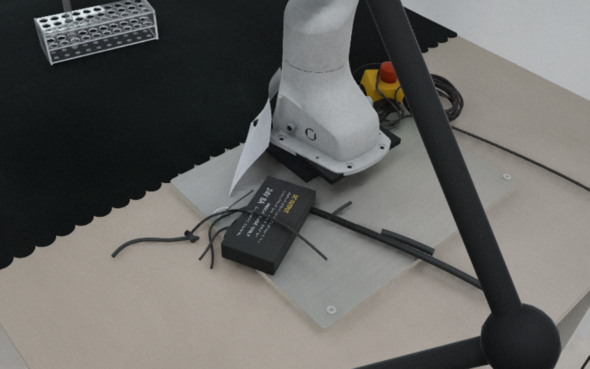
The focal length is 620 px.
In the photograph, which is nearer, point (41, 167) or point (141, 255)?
point (141, 255)

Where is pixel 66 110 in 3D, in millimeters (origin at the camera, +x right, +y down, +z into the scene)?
(-461, -150, 1253)

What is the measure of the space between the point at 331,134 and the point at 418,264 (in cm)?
25.1

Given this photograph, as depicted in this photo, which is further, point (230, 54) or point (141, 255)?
point (230, 54)

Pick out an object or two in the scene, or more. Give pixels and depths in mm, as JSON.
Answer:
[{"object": "power supply", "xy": [266, 251], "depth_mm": 938}, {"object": "clear test tube rack", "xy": [118, 33], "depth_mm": 1407}]

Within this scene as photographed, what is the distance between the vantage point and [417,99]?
1.408 ft

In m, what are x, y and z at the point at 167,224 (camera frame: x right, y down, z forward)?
(-0.214, 0.066, 1.036)

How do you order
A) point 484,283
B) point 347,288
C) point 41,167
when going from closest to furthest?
1. point 484,283
2. point 347,288
3. point 41,167

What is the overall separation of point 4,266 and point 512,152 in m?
0.91

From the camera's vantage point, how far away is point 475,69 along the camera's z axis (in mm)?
1428

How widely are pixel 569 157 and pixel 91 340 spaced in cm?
92.5

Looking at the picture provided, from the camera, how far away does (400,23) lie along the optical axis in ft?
1.39

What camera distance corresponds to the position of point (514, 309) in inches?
17.19

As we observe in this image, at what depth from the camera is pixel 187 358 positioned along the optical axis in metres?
0.85

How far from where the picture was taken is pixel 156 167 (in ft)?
3.73

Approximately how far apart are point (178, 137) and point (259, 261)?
0.38m

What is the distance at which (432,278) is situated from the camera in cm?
97.4

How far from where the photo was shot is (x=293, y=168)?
1.11 m
